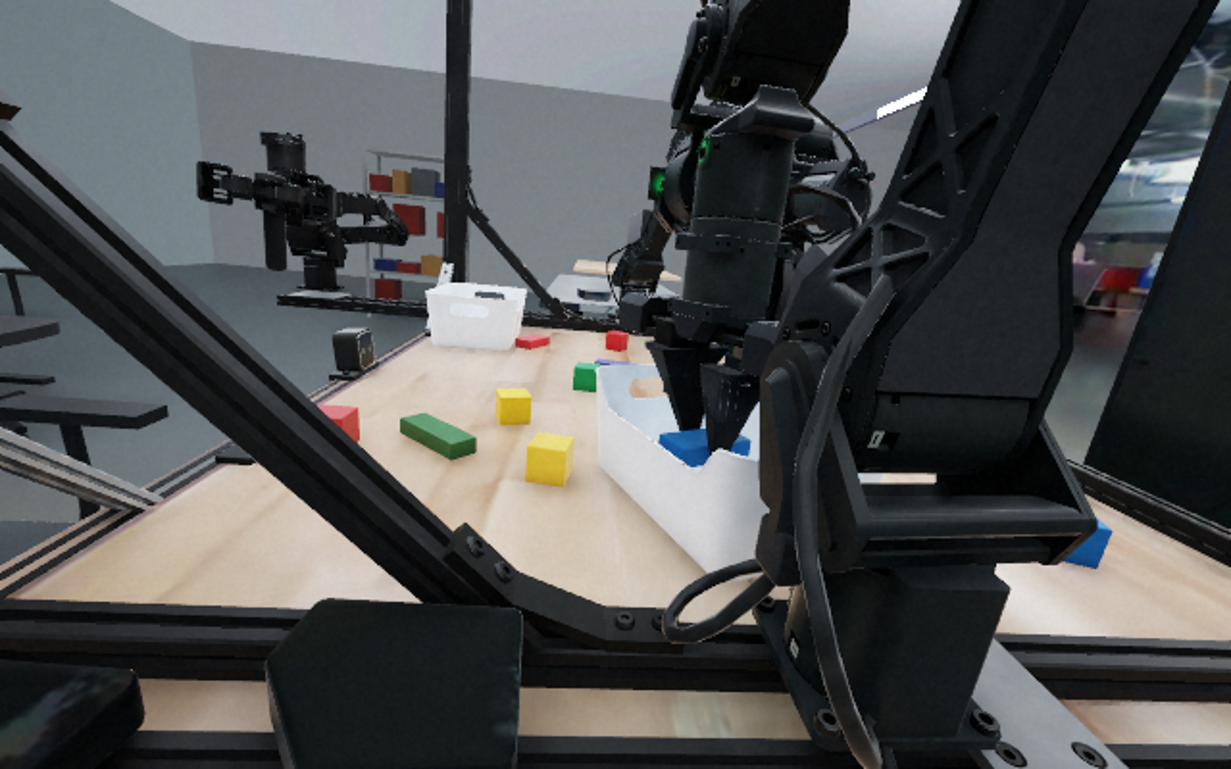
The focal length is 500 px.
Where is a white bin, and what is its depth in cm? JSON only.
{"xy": [452, 320], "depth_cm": 76.4}
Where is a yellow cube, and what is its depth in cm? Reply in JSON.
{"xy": [551, 460], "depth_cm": 37.3}
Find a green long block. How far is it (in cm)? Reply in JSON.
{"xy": [435, 431], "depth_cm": 41.9}
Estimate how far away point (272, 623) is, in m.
0.205
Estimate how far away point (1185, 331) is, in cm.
137.5
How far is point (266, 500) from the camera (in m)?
0.322
